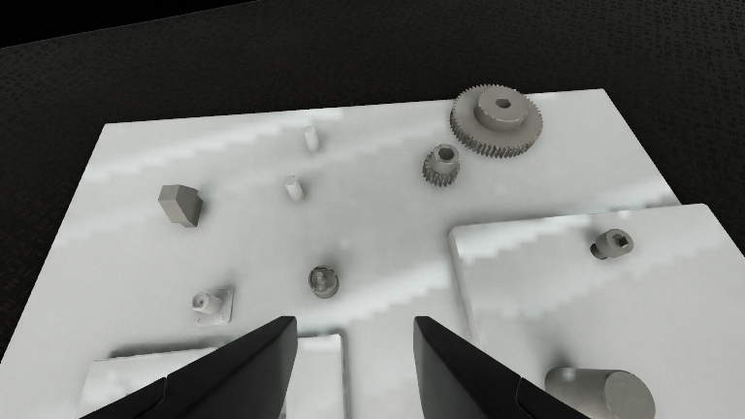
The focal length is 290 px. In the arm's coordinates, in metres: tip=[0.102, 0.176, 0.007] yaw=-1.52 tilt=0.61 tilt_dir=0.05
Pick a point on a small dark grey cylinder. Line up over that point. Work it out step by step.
Small dark grey cylinder: pixel (327, 281)
Going straight down, the gripper lands at: (362, 346)
Offset right in the picture ≈ -0.019 m
Offset up in the picture ≈ 0.029 m
Picture right, in the arm's axes = (cos(yaw), sin(yaw)) = (cos(-1.52), sin(-1.52)) = (0.051, -0.999)
Picture up, in the arm's axes = (-sin(yaw), cos(yaw)) = (0.999, 0.051)
Move = offset right · picture right + offset up · picture up = -0.019 · (0.051, -0.999) + 0.029 · (0.999, 0.051) = (0.028, 0.020) m
New position = tip + move = (0.102, 0.176) + (0.028, 0.020) = (0.130, 0.196) m
Length of the move = √(0.028² + 0.020²) = 0.034 m
Lined up before moving (within 0.02 m)? 0.034 ≥ 0.02, so no
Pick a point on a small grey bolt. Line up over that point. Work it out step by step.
Small grey bolt: pixel (619, 245)
Going straight down, the gripper lands at: (362, 346)
Offset right in the picture ≈ 0.127 m
Offset up in the picture ≈ 0.044 m
Picture right, in the arm's axes = (cos(yaw), sin(yaw)) = (cos(-1.52), sin(-1.52)) = (0.051, -0.999)
Picture up, in the arm's axes = (-sin(yaw), cos(yaw)) = (0.999, 0.051)
Move = offset right · picture right + offset up · picture up = 0.127 · (0.051, -0.999) + 0.044 · (0.999, 0.051) = (0.050, -0.125) m
New position = tip + move = (0.102, 0.176) + (0.050, -0.125) = (0.152, 0.051) m
Length of the move = √(0.050² + (-0.125)²) = 0.135 m
Lined up before moving (within 0.02 m)? 0.135 ≥ 0.02, so no
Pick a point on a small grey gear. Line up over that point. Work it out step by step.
Small grey gear: pixel (439, 174)
Going straight down, the gripper lands at: (362, 346)
Offset right in the picture ≈ 0.047 m
Offset up in the picture ≈ 0.097 m
Picture right, in the arm's axes = (cos(yaw), sin(yaw)) = (cos(-1.52), sin(-1.52)) = (0.051, -0.999)
Picture up, in the arm's axes = (-sin(yaw), cos(yaw)) = (0.999, 0.051)
Move = offset right · picture right + offset up · picture up = 0.047 · (0.051, -0.999) + 0.097 · (0.999, 0.051) = (0.099, -0.042) m
New position = tip + move = (0.102, 0.176) + (0.099, -0.042) = (0.201, 0.134) m
Length of the move = √(0.099² + (-0.042)²) = 0.108 m
Lined up before moving (within 0.02 m)? 0.108 ≥ 0.02, so no
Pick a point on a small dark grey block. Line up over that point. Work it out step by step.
Small dark grey block: pixel (184, 206)
Going straight down, the gripper lands at: (362, 346)
Offset right in the picture ≈ -0.101 m
Offset up in the picture ≈ 0.070 m
Picture right, in the arm's axes = (cos(yaw), sin(yaw)) = (cos(-1.52), sin(-1.52)) = (0.051, -0.999)
Picture up, in the arm's axes = (-sin(yaw), cos(yaw)) = (0.999, 0.051)
Move = offset right · picture right + offset up · picture up = -0.101 · (0.051, -0.999) + 0.070 · (0.999, 0.051) = (0.065, 0.104) m
New position = tip + move = (0.102, 0.176) + (0.065, 0.104) = (0.167, 0.280) m
Length of the move = √(0.065² + 0.104²) = 0.123 m
Lined up before moving (within 0.02 m)? 0.123 ≥ 0.02, so no
